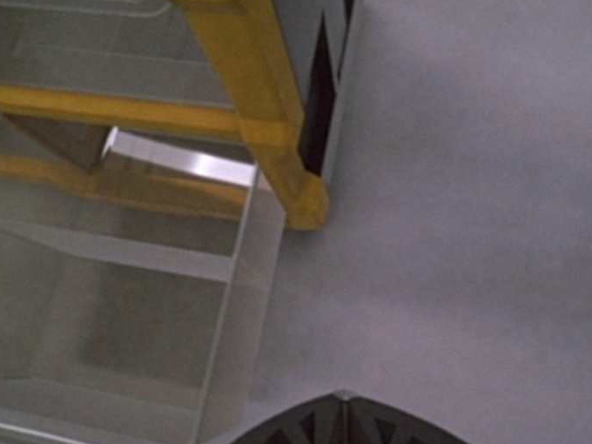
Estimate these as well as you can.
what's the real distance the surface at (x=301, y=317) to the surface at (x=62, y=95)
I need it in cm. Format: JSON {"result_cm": 15.7}
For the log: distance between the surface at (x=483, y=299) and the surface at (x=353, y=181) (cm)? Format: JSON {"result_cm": 9.4}
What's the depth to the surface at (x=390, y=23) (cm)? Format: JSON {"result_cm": 32.5}
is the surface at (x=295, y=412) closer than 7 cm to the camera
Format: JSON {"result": false}
